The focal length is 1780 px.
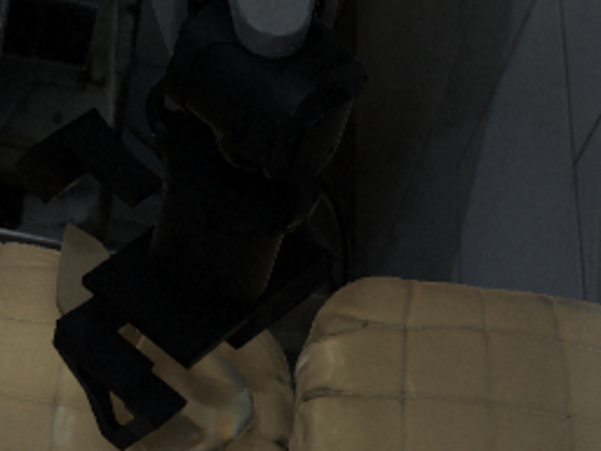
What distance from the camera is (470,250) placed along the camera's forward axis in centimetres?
189.4

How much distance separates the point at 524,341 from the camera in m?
0.955

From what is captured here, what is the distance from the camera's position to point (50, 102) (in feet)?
4.904

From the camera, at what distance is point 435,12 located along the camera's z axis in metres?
2.278

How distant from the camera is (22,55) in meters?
1.437

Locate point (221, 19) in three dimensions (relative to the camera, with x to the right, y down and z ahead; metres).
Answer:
(-0.031, -0.083, 0.732)

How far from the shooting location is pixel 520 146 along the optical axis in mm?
1774

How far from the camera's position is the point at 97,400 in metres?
0.859

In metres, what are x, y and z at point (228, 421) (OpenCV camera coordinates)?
(-0.036, 0.099, 0.904)

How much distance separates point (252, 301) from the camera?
83.1 cm

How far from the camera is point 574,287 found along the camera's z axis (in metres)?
1.524

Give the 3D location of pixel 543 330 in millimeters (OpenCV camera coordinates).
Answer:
(132, 57, 966)
